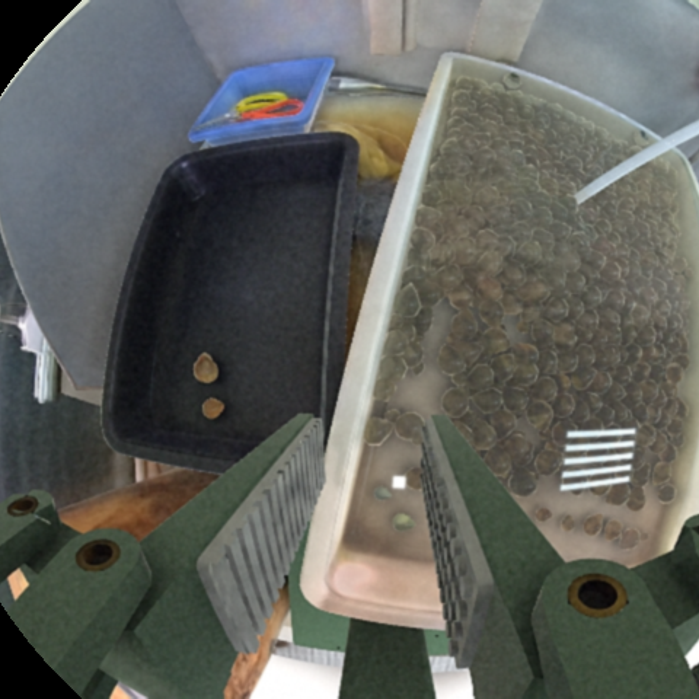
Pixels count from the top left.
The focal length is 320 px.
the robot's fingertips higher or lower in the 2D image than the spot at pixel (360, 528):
higher
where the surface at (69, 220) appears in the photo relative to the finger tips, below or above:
above
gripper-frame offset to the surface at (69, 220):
31 cm left; 15 cm up; 10 cm forward
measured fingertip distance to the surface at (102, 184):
39 cm
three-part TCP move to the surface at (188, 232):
24 cm left; 15 cm up; 24 cm forward
